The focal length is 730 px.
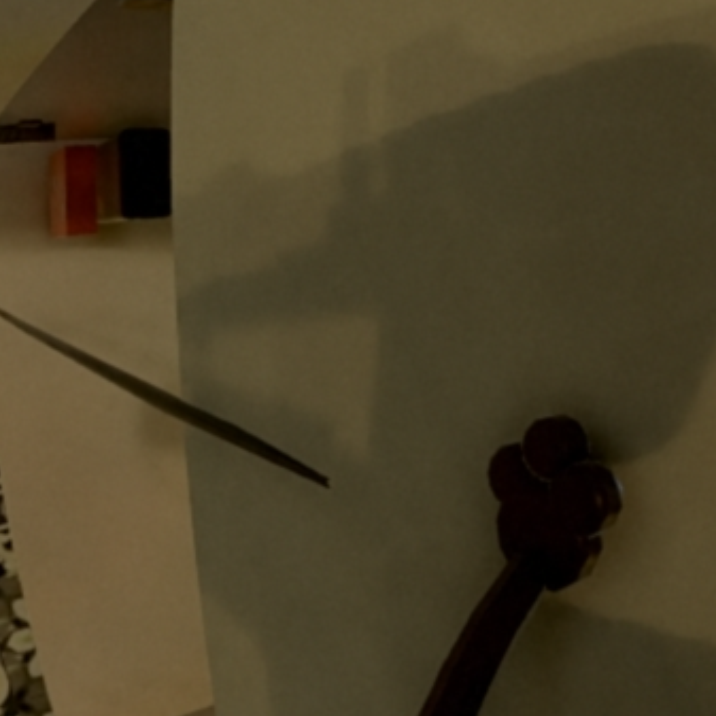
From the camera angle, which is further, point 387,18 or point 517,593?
point 387,18

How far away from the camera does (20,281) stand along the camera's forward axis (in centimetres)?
76.3

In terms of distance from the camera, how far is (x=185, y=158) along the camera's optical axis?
0.558 ft

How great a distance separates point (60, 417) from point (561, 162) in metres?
0.824

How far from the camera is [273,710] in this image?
0.556 feet

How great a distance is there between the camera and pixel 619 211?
0.076 m

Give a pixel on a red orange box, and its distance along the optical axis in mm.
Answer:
(66, 215), 708 mm

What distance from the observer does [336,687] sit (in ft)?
0.459

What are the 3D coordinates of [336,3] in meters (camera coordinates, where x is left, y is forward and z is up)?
(0.004, 0.114, 0.061)

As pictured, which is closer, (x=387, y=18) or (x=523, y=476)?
(x=523, y=476)

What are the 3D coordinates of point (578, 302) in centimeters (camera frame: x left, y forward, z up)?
(-2.6, 8.2, 0.7)

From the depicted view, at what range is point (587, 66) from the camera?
77mm

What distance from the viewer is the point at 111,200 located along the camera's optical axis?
72.7cm

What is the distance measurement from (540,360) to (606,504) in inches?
0.81

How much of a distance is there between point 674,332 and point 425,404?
43 millimetres

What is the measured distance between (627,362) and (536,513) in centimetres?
2.1

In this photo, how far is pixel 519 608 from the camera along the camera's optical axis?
8.1 centimetres
